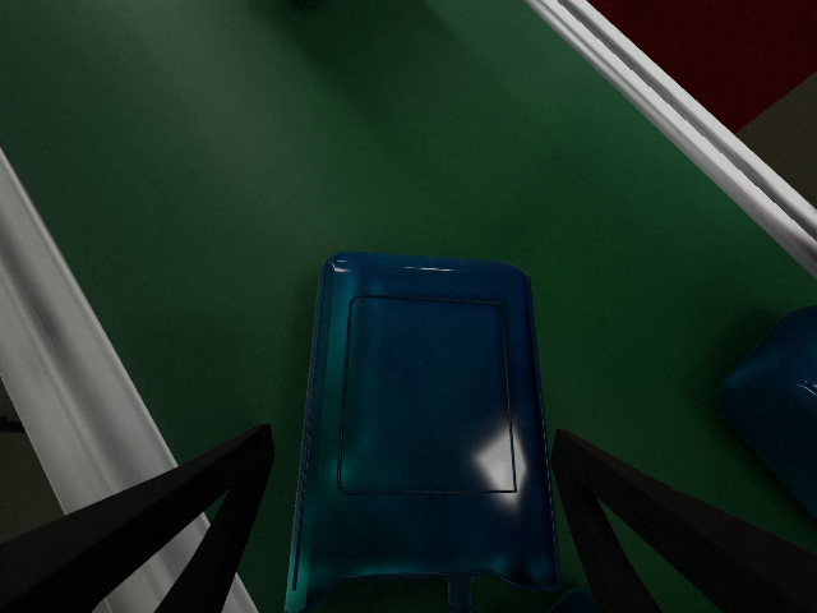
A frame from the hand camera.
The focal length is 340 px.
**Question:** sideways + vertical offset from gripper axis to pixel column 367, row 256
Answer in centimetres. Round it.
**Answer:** Go 2cm left and 5cm up.

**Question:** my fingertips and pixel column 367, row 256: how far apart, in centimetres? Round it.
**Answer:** About 7cm.

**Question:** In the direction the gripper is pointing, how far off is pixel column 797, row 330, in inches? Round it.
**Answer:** Pixel column 797, row 330: 3in.

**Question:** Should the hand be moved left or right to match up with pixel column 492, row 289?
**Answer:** It's right for pixel column 492, row 289.

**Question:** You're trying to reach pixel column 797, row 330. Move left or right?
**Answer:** Pretty sure it's right.

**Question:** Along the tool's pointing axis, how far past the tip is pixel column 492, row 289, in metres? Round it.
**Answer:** 0.05m ahead.

